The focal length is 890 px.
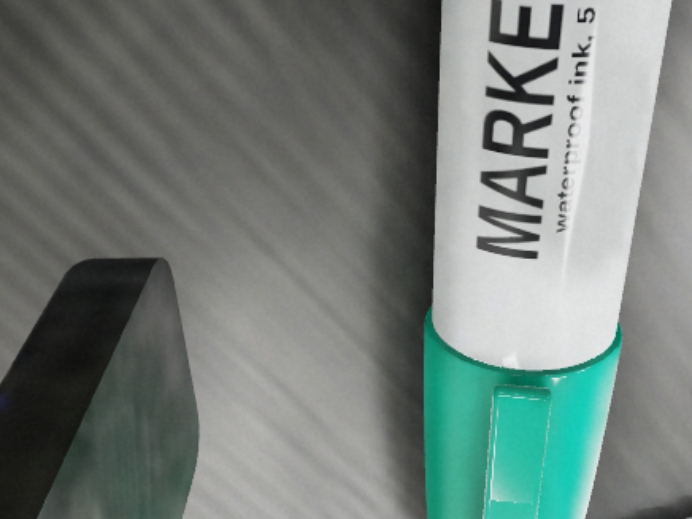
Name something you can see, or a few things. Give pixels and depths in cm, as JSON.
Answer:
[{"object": "green marker", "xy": [511, 138], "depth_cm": 7.9}]

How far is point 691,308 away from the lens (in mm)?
110

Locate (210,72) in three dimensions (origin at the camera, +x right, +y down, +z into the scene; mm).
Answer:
(-14, -20, 96)

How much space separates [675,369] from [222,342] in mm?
59

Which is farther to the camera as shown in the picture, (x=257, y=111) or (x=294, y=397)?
(x=294, y=397)

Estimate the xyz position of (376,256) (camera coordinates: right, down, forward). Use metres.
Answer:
(0.004, 0.000, 0.108)

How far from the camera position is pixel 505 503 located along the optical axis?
9.9cm

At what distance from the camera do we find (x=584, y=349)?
3.63 inches

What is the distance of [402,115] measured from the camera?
9.8cm

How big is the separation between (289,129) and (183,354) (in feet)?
0.109

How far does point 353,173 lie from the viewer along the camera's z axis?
0.102 meters

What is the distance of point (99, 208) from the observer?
0.349ft

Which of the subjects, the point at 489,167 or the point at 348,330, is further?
the point at 348,330

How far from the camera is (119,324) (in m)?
0.061

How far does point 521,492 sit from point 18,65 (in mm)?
71

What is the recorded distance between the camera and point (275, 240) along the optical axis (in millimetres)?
107

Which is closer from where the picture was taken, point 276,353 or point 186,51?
point 186,51

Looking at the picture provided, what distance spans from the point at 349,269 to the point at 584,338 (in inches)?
1.21
